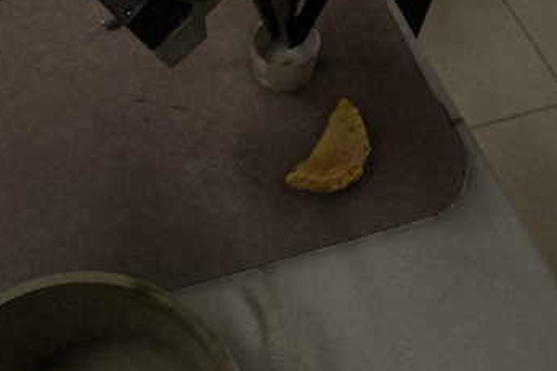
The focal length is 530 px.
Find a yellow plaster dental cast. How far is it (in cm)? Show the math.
Location: (329, 175)
Edge pixels: (313, 191), (362, 121)
Size in pixels = √((362 - 313)² + (191 - 121)²) = 85 px
Actual size ≈ 5.3 cm
Distance from the camera = focal length · actual size / size in pixels = 530 · 5.3 / 85 = 33.0 cm
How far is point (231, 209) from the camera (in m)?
0.329
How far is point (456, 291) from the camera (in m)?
0.308
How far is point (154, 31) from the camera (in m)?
0.238
